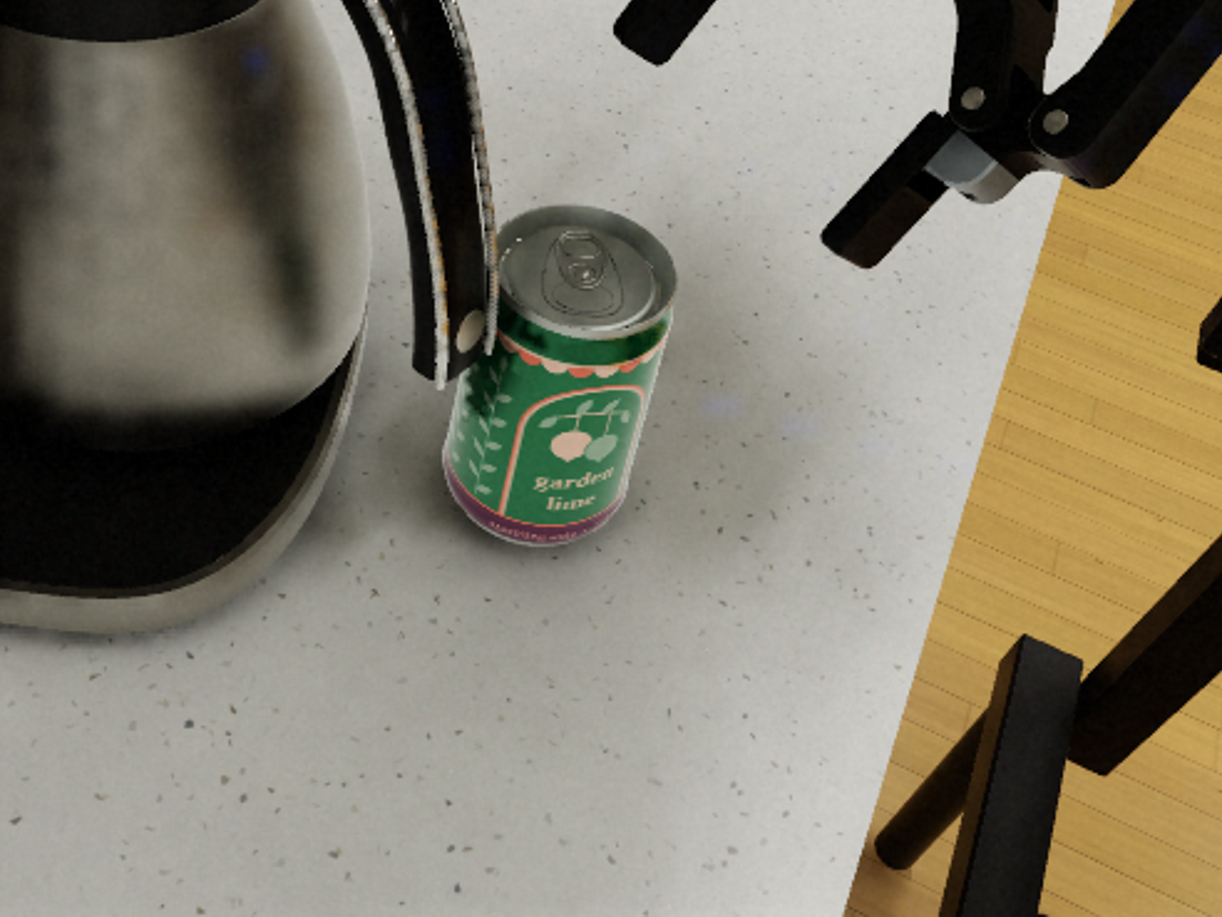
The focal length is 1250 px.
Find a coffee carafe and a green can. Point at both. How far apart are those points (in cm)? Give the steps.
Coffee carafe: pixel (103, 185), depth ≈ 29.8 cm
Green can: pixel (512, 406), depth ≈ 33.6 cm
Offset in the image plane ≈ 11.1 cm
Depth offset = 33.6 − 29.8 = 3.8 cm
Total distance = √(offset in the image plane² + depth offset²) = √(11.1² + 3.8²) = 11.7 cm
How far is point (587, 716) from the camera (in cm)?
34.4
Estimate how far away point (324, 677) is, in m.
0.34
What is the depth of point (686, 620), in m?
0.37
